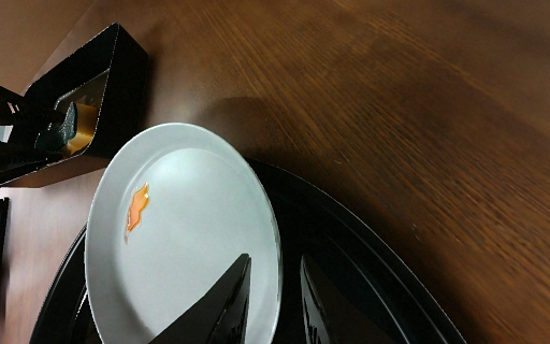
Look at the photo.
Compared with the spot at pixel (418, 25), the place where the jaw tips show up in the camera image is lower.
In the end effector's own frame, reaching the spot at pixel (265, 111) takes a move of 11 mm left, 69 mm up and 104 mm forward.
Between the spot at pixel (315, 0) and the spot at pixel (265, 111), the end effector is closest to the spot at pixel (265, 111).
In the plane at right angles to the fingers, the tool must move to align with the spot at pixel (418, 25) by 99 mm right and 128 mm up.
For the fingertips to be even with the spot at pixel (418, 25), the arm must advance 90 mm.
